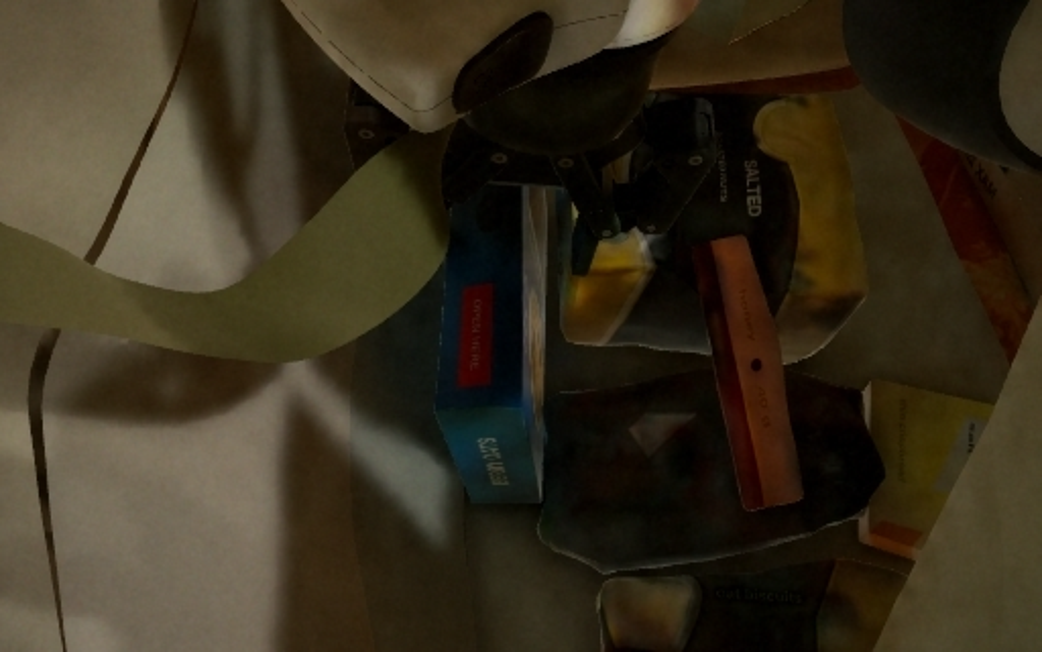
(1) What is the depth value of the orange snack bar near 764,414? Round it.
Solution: 43 centimetres
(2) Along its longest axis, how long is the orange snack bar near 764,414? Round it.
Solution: 13 centimetres
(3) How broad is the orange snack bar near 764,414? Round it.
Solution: 3 centimetres
